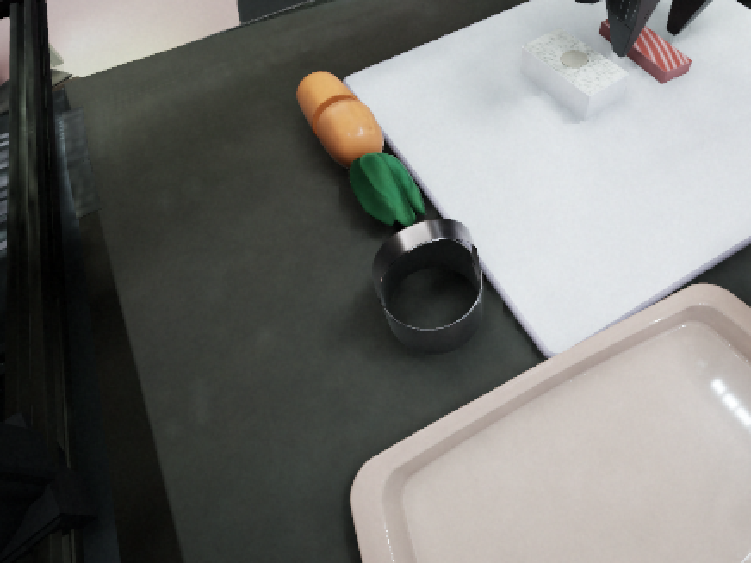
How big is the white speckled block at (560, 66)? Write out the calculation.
True span: about 7.7 cm
Opposite edges: (527, 44), (615, 103)
Span in pixels = sqrt((615 - 527)^2 + (103 - 44)^2) = 106 px
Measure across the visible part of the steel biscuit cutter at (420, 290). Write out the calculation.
True span: about 5.5 cm
Opposite edges: (379, 301), (481, 275)
Span in pixels = sqrt((481 - 379)^2 + (301 - 275)^2) = 105 px
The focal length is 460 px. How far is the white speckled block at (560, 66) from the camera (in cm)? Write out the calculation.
Distance from the camera = focal length * true span / span in pixels = 460 * 7.7 / 106 = 33.4 cm
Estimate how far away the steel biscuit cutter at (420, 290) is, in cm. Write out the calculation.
Distance from the camera = focal length * true span / span in pixels = 460 * 5.5 / 105 = 24.1 cm
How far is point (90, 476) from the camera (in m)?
0.232
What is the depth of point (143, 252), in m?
0.301
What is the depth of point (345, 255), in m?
0.288
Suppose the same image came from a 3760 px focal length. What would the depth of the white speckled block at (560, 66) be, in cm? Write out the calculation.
Distance from the camera = focal length * true span / span in pixels = 3760 * 7.7 / 106 = 273.1 cm
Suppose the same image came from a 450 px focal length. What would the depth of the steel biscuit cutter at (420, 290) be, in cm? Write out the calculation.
Distance from the camera = focal length * true span / span in pixels = 450 * 5.5 / 105 = 23.6 cm
